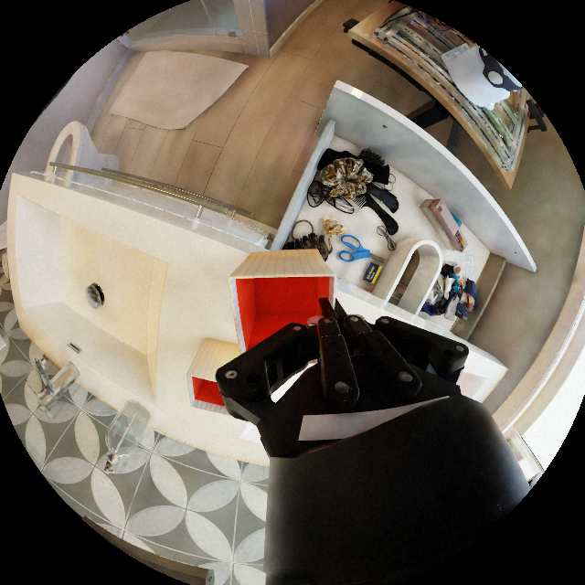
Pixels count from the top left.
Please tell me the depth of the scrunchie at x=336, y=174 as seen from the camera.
Around 379 millimeters.
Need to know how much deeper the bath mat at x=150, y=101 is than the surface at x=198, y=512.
Around 473 millimeters.
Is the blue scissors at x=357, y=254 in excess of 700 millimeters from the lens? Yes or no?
No.
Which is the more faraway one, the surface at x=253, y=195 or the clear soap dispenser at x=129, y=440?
The surface at x=253, y=195.
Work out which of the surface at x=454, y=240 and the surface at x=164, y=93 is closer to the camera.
The surface at x=454, y=240.
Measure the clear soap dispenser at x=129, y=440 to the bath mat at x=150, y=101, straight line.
Around 1644 millimeters.
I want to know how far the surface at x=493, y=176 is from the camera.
Around 545 millimeters.
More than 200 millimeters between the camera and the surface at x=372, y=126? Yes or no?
Yes.
